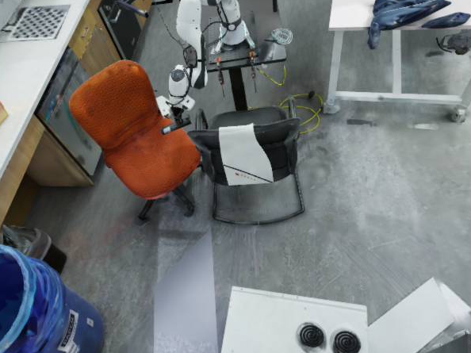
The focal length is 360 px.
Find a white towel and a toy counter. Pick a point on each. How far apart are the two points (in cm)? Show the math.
White towel: pixel (250, 159), depth ≈ 177.8 cm
Toy counter: pixel (254, 324), depth ≈ 165.2 cm
Gap in the image plane ≈ 76.2 cm
Depth gap = 177.8 − 165.2 = 12.6 cm
Total distance = √(gap in the image plane² + depth gap²) = √(76.2² + 12.6²) = 77.2 cm
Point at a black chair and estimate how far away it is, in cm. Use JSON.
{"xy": [285, 136], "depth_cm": 189.7}
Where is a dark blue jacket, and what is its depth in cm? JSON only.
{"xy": [396, 3], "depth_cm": 203.2}
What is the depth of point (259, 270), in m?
2.241
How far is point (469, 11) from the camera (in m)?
1.952
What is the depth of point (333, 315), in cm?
160.6
